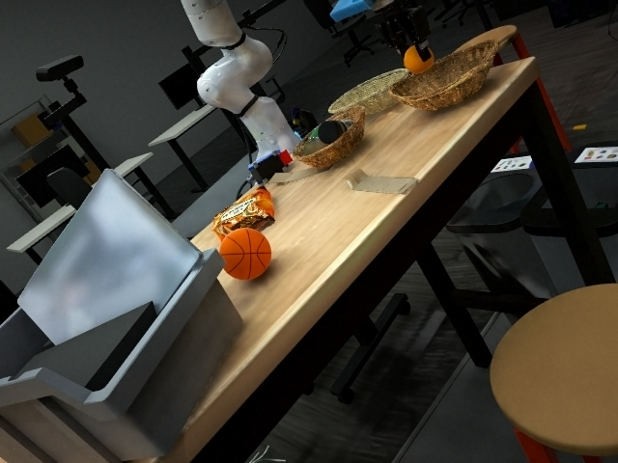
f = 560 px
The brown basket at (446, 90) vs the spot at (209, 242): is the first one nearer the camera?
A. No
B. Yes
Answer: B
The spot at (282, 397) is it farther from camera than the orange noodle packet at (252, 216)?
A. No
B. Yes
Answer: A
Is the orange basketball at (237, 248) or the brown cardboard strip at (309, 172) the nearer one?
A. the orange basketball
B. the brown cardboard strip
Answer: A
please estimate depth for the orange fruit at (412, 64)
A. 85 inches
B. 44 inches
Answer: B
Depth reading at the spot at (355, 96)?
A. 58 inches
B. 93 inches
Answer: A
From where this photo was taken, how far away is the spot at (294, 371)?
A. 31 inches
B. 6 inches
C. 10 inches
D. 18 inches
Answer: A
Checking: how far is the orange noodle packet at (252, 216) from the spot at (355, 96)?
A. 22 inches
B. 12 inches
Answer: A
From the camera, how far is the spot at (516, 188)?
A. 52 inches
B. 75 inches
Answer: B
